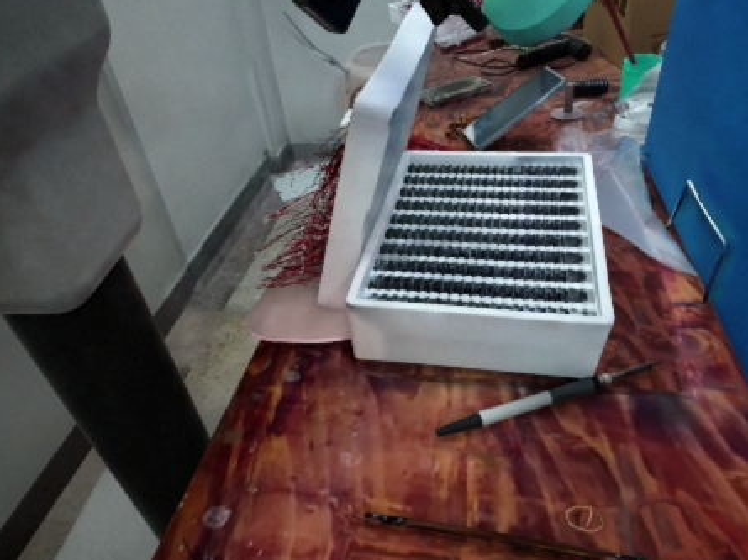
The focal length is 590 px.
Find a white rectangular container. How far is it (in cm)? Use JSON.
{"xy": [496, 226], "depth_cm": 67.7}
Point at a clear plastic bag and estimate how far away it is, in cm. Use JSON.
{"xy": [621, 182], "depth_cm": 76.8}
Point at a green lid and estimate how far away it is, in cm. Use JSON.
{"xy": [523, 5], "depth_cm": 32.2}
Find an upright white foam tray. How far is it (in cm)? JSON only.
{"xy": [363, 170], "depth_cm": 55.4}
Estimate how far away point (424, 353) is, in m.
0.592
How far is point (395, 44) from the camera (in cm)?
63.1
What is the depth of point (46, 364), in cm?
60.0
